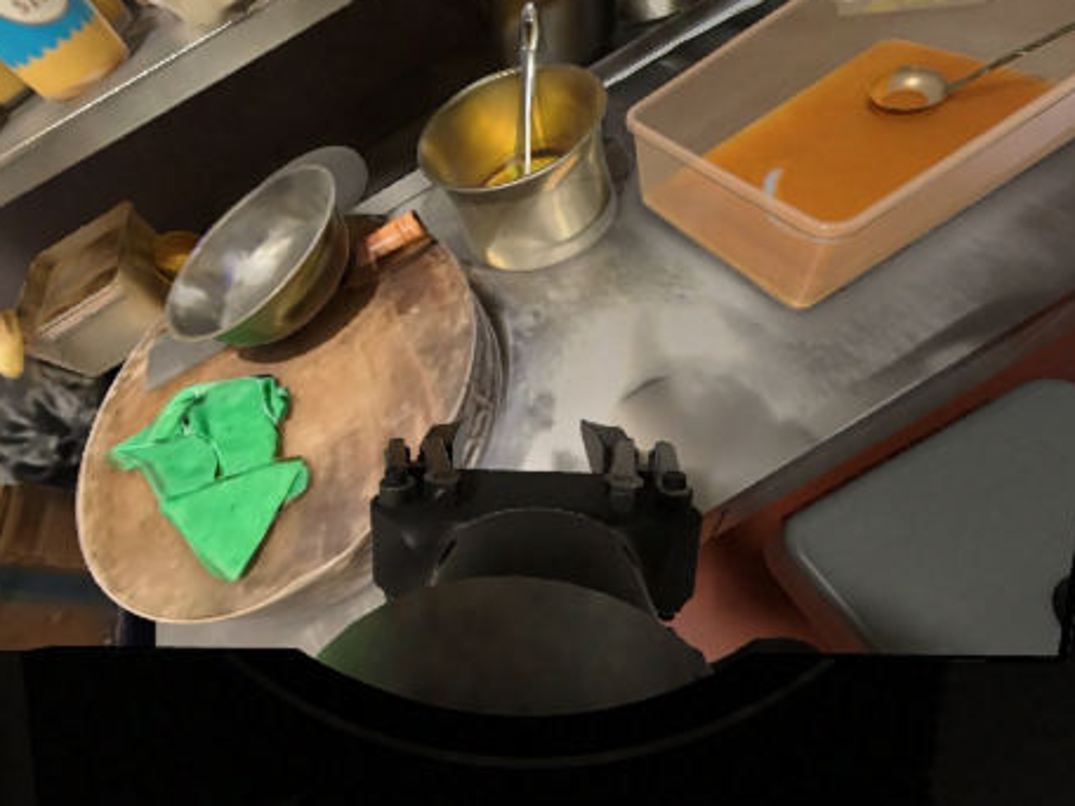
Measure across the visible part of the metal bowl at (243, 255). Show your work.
Physical size ≈ 16.6 cm
Edges: (191, 343), (334, 200)
Apparent size = sqrt((334 - 191)^2 + (343 - 200)^2) = 202 px
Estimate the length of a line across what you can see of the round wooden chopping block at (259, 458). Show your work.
Physical size ≈ 41.0 cm
Edges: (75, 513), (501, 386)
Apparent size = sqrt((501 - 75)^2 + (513 - 386)^2) = 445 px
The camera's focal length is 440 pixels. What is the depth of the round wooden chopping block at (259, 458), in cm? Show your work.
Depth = focal length * physical size / apparent size = 440 * 41.0 / 445 = 40.5 cm
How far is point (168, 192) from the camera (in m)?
0.763
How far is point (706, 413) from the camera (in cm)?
36.6
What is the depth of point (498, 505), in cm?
12.4
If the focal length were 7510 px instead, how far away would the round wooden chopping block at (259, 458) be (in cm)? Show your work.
Depth = focal length * physical size / apparent size = 7510 * 41.0 / 445 = 691.9 cm
